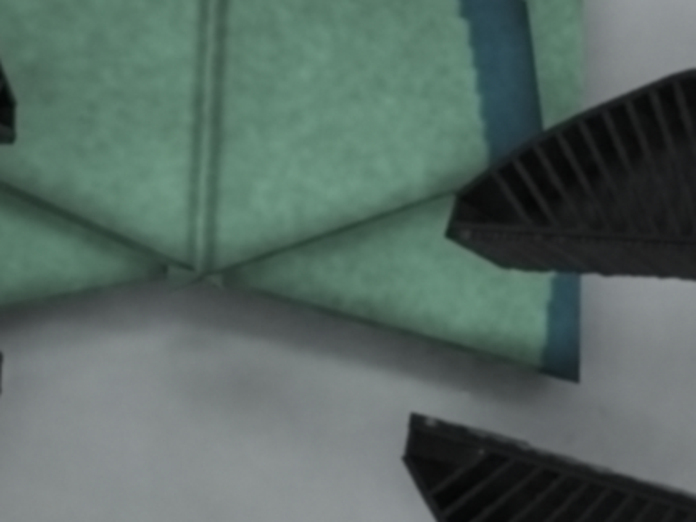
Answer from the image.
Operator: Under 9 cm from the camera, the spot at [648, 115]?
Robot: No.
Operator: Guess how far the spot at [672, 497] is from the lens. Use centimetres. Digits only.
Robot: 19.5
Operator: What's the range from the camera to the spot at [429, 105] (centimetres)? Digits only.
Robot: 25.4
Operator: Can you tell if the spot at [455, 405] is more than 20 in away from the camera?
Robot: No.
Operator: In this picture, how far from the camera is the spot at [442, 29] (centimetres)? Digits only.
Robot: 25.5
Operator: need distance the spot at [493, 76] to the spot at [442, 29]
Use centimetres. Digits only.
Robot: 1.4
